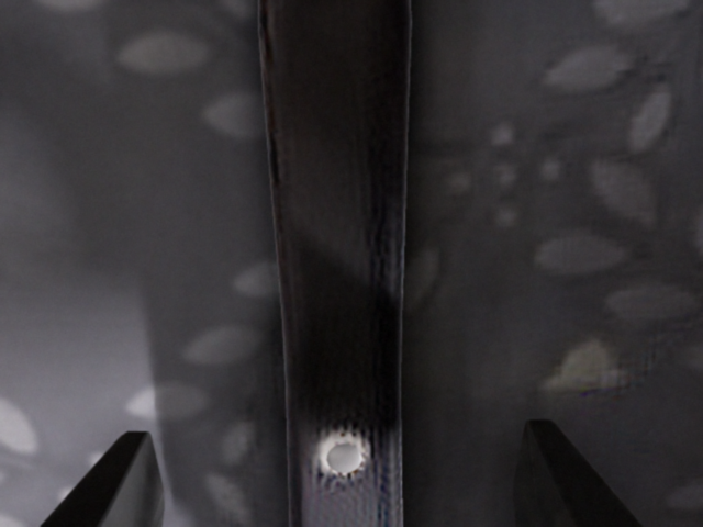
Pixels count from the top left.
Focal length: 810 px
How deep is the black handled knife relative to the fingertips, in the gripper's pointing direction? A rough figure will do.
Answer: 1 cm
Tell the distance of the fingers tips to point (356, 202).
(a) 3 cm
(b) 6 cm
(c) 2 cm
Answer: (a)
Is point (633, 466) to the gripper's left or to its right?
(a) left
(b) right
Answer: (b)
